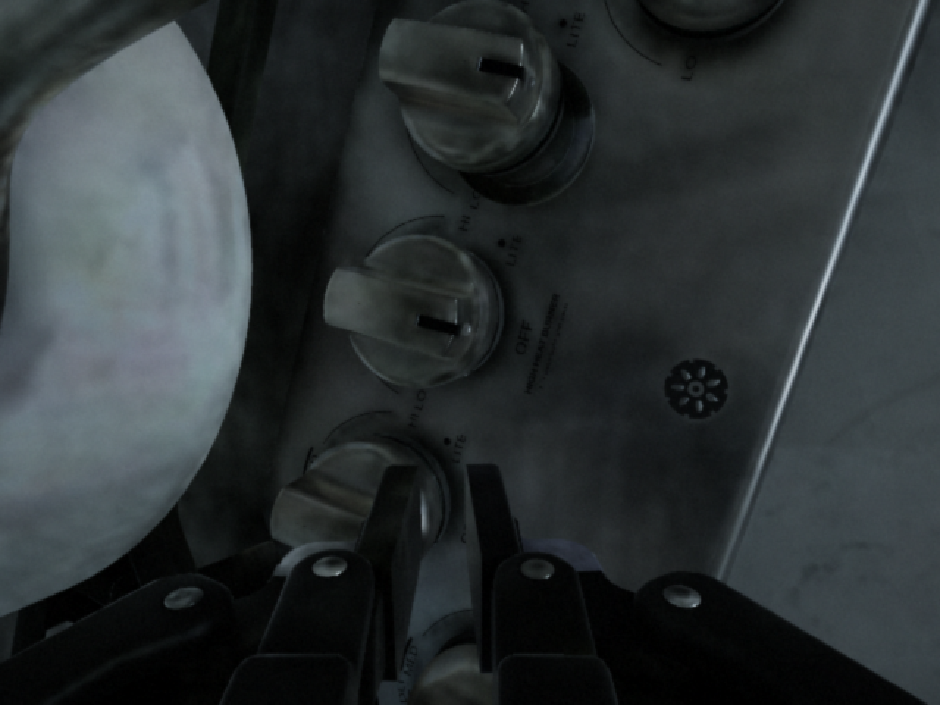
The distance from the camera to the stove knob @ (x=394, y=306) is 16.4 cm.
Counting only the direction the gripper points, the surface at (x=570, y=307) is ahead of the jaw tips by 6.1 cm.
Between the surface at (x=256, y=147) and the surface at (x=768, y=129), the closer to the fingers is the surface at (x=768, y=129).
The stove knob @ (x=394, y=306) lies to the gripper's left.
